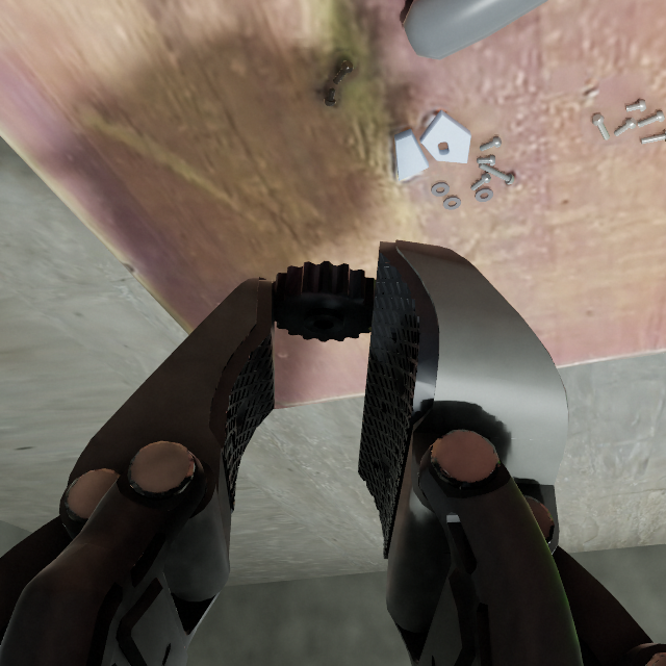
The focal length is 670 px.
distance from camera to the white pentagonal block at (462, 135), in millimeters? I'd estimate 274 millimeters.
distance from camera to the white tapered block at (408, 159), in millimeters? I'd estimate 285 millimeters.
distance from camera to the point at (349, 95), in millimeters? I'd estimate 261 millimeters.
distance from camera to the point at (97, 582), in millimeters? I'd estimate 67 millimeters.
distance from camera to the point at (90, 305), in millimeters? I'd estimate 1585 millimeters.
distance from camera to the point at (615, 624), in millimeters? I'd estimate 84 millimeters.
